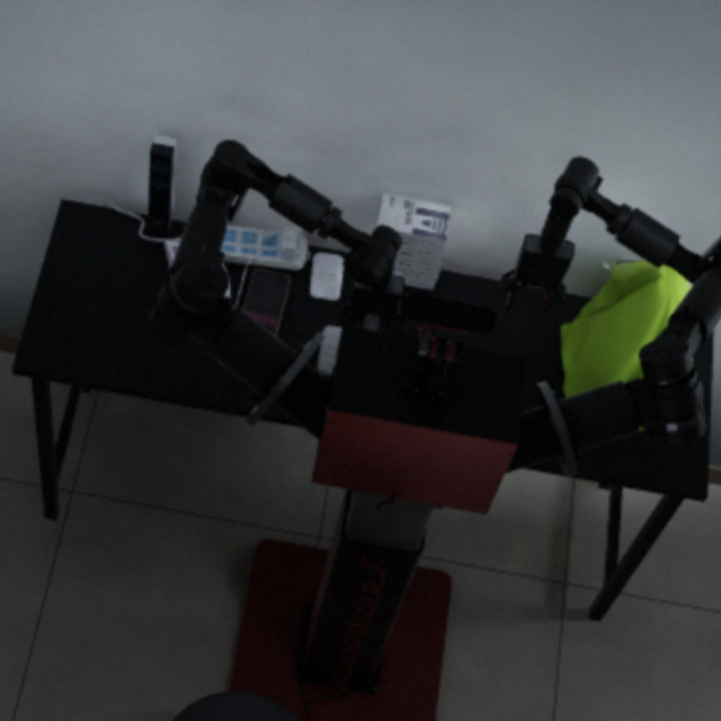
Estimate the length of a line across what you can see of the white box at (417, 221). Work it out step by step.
True size ≈ 14.2 cm
Endpoints: (378, 214), (448, 228)
Apparent size = √((448 - 378)² + (228 - 214)²) = 71 px
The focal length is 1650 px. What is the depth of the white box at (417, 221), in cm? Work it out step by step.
Depth = focal length · true size / apparent size = 1650 · 14.2 / 71 = 330.0 cm
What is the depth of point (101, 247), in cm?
341.8
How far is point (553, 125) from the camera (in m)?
3.078
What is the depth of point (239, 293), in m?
3.392
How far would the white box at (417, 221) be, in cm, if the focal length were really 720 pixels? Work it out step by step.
Depth = focal length · true size / apparent size = 720 · 14.2 / 71 = 144.0 cm
